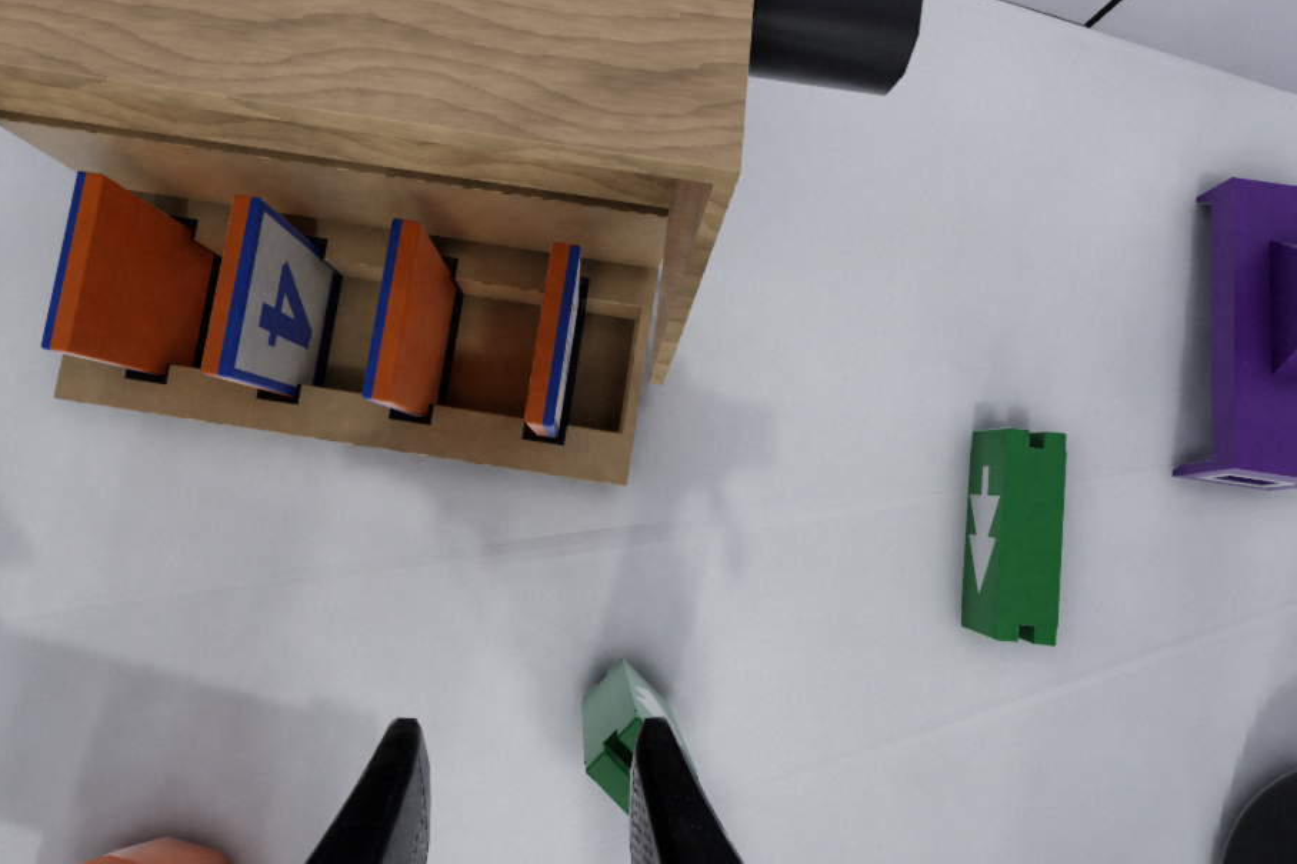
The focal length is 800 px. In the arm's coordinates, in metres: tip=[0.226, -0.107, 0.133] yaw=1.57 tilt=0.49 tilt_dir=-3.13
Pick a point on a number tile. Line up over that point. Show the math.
Number tile: pixel (544, 373)
Going straight down, the gripper lands at: (552, 609)
Gap right in the image: about 0.000 m
Gap up in the image: about 0.075 m
Image right, in the arm's axes = (cos(yaw), sin(yaw)) = (cos(1.57), sin(1.57)) = (0.001, 1.000)
Image up, in the arm's axes = (-sin(yaw), cos(yaw)) = (-1.000, 0.001)
Move = gap right * image right + gap up * image up = 0.000 * (0.001, 1.000) + 0.075 * (-1.000, 0.001) = (-0.075, 0.000) m
Goal = tip + move = (0.226, -0.107) + (-0.075, 0.000) = (0.151, -0.107) m
Length of the move = sqrt((-0.075)^2 + 0.000^2) = 0.075 m
Lined up already (within 0.02 m)? 0.075 >= 0.02, so no
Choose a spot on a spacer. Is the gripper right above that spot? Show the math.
Spacer: pixel (1020, 587)
Going straight down, the gripper lands at: (552, 609)
Gap right in the image: about 0.154 m
Gap up in the image: about 0.011 m
Image right, in the arm's axes = (cos(yaw), sin(yaw)) = (cos(1.57), sin(1.57)) = (0.001, 1.000)
Image up, in the arm's axes = (-sin(yaw), cos(yaw)) = (-1.000, 0.001)
Move = gap right * image right + gap up * image up = 0.154 * (0.001, 1.000) + 0.011 * (-1.000, 0.001) = (-0.011, 0.154) m
Goal = tip + move = (0.226, -0.107) + (-0.011, 0.154) = (0.215, 0.047) m
Length of the move = sqrt((-0.011)^2 + 0.154^2) = 0.154 m
Lined up (within 0.02 m)? 0.154 >= 0.02, so no
